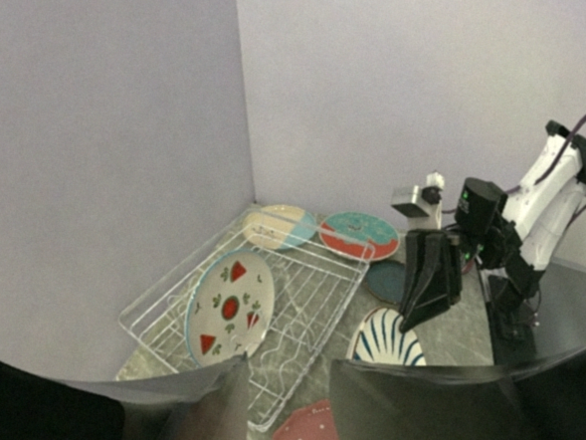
Relative to the camera, is the white wire dish rack at x=297, y=222 farther off than the point at x=289, y=240? Yes or no? No
Relative to the camera, is the point at x=182, y=86 farther off than the point at x=232, y=300? Yes or no? Yes
Relative to the camera, is the point at x=319, y=174 farther off than the point at x=91, y=1? Yes or no? Yes
For this image, determine the depth of the point at x=479, y=194. Give it in millimetres. Reply in plain English. 318 mm, roughly.
For this image, determine the depth of the point at x=466, y=261. Give it in millimetres. Reply in plain English. Estimated at 340 mm.
